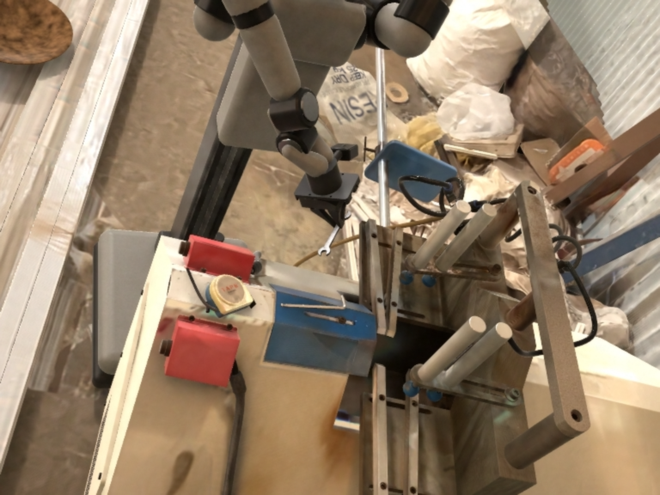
What's the straight distance from the hose @ column 595, row 324 over to the metal guide bar @ column 374, row 290 (m)? Round it. Number only.
0.4

Would the spot at pixel column 293, row 1 be more than 0.99 m from the camera in this shot? (yes/no)
Yes.

Work out which of the tape measure @ column 235, row 295 and the spot at pixel column 604, row 249 is closer to the camera.
tape measure @ column 235, row 295

Which is at less depth: the metal guide bar @ column 374, row 290 or the hose @ column 595, row 324?
hose

Is the spot at pixel column 488, row 137 farther from the camera than the spot at pixel column 304, row 204? (yes/no)
Yes.

